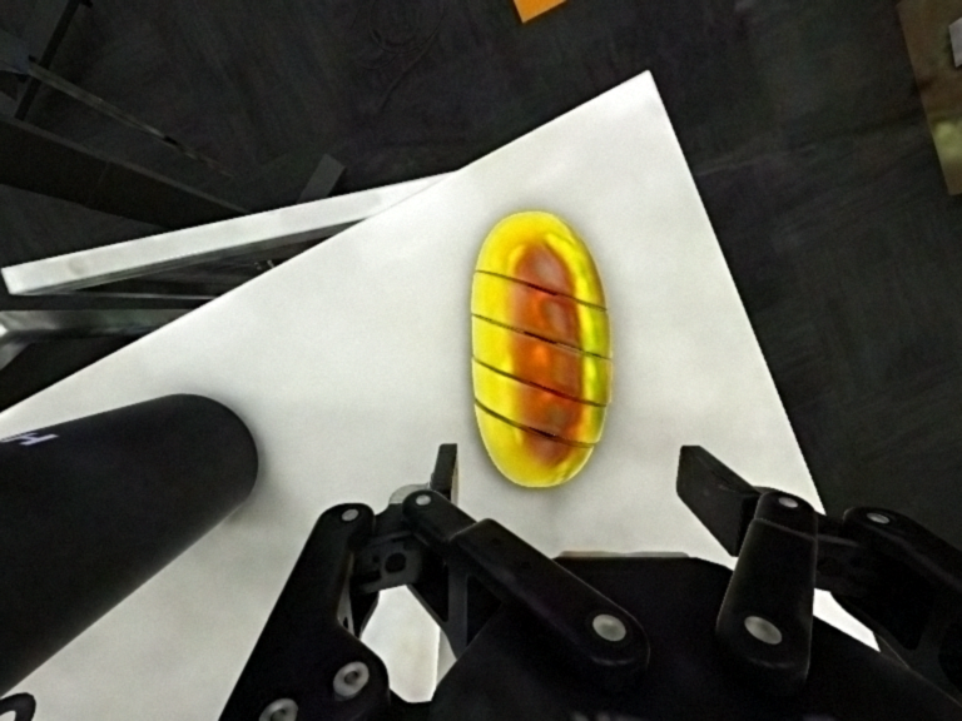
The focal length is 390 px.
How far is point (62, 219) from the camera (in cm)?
122.6
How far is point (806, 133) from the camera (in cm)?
119.7
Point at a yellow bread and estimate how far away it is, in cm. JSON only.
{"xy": [544, 268], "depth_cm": 19.4}
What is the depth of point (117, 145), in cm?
119.6
